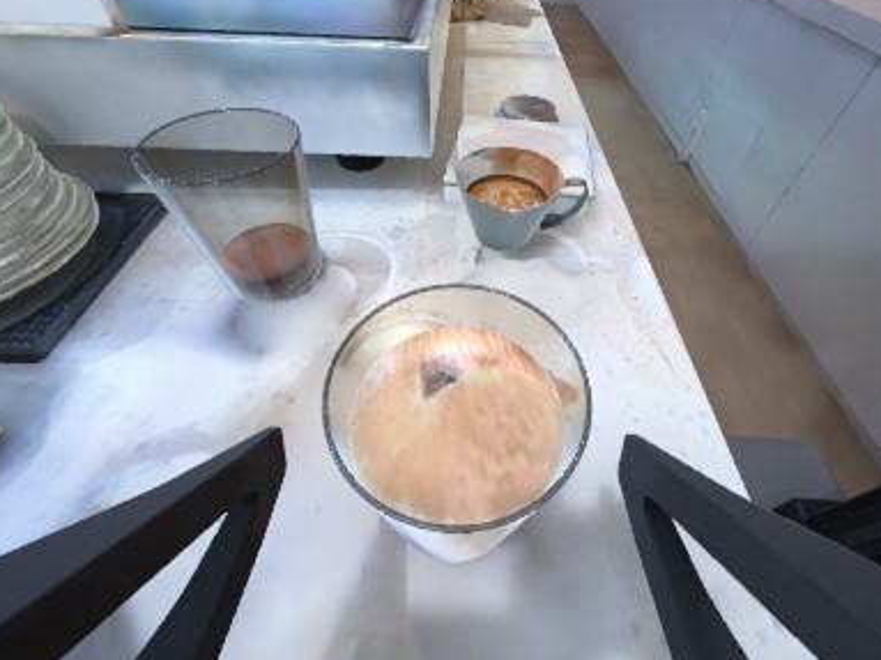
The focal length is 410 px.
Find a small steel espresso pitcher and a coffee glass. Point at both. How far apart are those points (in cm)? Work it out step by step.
Small steel espresso pitcher: at (495, 210), depth ≈ 25.1 cm
Coffee glass: at (468, 371), depth ≈ 14.5 cm
Difference across the image ≈ 7.6 cm
Depth difference = 25.1 − 14.5 = 10.6 cm
Distance = √(difference across the image² + depth difference²) = √(7.6² + 10.6²) = 13.0 cm
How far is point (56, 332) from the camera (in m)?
0.230
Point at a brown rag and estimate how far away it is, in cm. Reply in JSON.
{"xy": [502, 5], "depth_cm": 75.4}
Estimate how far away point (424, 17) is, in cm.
30.0
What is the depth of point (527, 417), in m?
0.134
